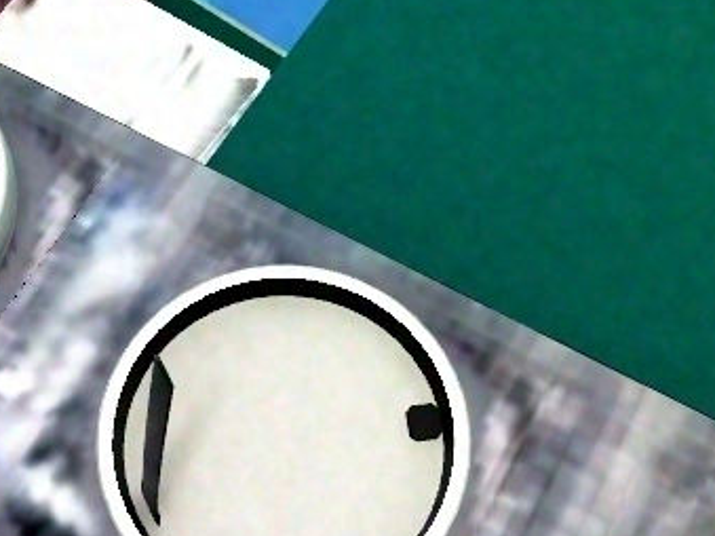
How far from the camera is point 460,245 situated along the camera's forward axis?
227 mm

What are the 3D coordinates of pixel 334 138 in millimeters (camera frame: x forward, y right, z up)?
(238, -6, 32)

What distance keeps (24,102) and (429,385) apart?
76mm

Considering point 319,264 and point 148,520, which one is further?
point 319,264

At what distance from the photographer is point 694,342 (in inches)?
8.64

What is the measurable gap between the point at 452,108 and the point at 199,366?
137mm

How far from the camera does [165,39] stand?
0.503 metres

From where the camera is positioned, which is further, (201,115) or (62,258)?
(201,115)

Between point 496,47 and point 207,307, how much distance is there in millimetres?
150

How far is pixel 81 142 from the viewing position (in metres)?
0.144

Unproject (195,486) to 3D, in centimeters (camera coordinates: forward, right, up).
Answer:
(11.9, -2.1, -2.8)

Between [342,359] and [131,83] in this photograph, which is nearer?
[342,359]

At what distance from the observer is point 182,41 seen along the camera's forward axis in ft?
1.649

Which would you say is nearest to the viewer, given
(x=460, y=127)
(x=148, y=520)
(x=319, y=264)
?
(x=148, y=520)

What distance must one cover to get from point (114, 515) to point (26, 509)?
0.055 feet

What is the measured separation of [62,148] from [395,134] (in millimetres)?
110

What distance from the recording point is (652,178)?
23.8 cm

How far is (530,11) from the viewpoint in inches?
10.19

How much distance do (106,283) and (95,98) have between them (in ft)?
1.232

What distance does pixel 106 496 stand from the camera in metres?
0.113

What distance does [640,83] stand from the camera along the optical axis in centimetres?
25.1

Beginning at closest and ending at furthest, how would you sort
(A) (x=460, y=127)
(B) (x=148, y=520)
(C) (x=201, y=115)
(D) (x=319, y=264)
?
1. (B) (x=148, y=520)
2. (D) (x=319, y=264)
3. (A) (x=460, y=127)
4. (C) (x=201, y=115)

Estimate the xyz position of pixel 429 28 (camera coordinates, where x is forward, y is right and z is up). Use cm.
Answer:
(25.5, 1.8, 6.2)
